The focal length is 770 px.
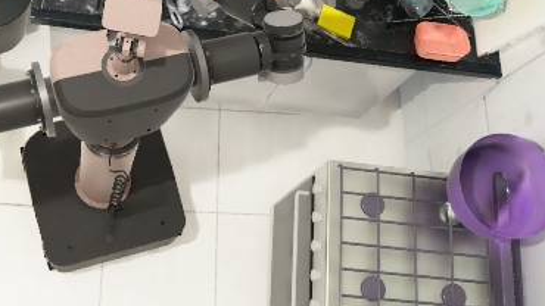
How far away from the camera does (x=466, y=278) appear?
228.9 cm

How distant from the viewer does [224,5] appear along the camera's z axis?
1.865 metres

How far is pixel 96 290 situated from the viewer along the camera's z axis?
2741mm

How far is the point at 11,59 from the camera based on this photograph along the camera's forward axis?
288.1cm

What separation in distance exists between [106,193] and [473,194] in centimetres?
111.4

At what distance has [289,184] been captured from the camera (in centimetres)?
302.9

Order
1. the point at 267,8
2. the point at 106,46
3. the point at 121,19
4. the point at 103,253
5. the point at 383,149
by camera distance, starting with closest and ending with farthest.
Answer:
the point at 121,19
the point at 106,46
the point at 267,8
the point at 103,253
the point at 383,149

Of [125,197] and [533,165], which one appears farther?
[125,197]

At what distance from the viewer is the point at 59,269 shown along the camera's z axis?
8.486 ft

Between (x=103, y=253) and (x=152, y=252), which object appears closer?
(x=103, y=253)

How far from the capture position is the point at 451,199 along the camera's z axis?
2.207 m

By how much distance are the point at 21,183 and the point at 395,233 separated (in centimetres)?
137.3

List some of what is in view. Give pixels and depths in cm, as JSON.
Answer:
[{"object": "yellow sponge", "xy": [330, 19], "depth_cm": 238.3}, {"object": "coral pink plastic container", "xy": [451, 49], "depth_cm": 246.9}, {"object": "purple plastic bowl", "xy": [539, 174], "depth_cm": 227.4}]

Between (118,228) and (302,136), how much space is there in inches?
35.01

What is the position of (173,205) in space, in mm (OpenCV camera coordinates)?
(-341, 180, 2633)

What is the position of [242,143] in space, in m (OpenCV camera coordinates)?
(-0.119, -0.038, 3.025)

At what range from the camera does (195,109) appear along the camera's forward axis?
9.887ft

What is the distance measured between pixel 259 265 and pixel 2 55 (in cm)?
127.4
